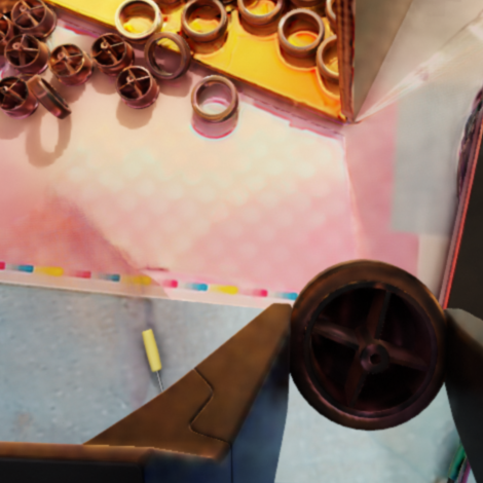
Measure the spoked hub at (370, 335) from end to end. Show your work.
Physical size ≈ 2.6 cm
Opposite edges: (370, 279), (370, 418)
Size in pixels = 418 - 279 = 139 px
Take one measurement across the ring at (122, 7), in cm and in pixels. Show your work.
Physical size ≈ 3.3 cm
Opposite edges: (120, 34), (156, 4)
Size in pixels = sqrt((156 - 120)^2 + (34 - 4)^2) = 47 px
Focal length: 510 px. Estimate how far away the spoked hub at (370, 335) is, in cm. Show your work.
Depth = focal length * physical size / size in pixels = 510 * 2.6 / 139 = 9.5 cm
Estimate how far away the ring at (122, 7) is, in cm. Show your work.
Depth = focal length * physical size / size in pixels = 510 * 3.3 / 47 = 35.8 cm
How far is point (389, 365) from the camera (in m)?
0.108
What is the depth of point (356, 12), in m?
0.208
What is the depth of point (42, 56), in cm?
36.2
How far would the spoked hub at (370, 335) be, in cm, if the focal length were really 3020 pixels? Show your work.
Depth = focal length * physical size / size in pixels = 3020 * 2.6 / 139 = 56.5 cm
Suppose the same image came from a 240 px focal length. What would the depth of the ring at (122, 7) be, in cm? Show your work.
Depth = focal length * physical size / size in pixels = 240 * 3.3 / 47 = 16.9 cm
